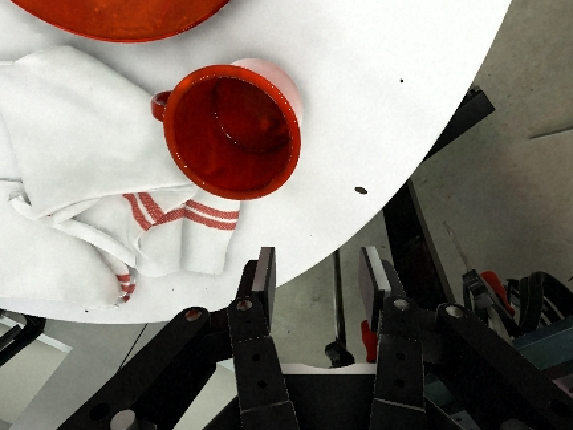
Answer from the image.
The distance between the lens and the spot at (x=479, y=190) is 1074 mm.
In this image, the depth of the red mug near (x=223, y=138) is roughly 307 mm.
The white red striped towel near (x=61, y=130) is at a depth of 321 mm.
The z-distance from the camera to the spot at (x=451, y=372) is 118 mm.
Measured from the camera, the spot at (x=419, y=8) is 244 mm away.
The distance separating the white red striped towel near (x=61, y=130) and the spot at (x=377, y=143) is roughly 281 mm.
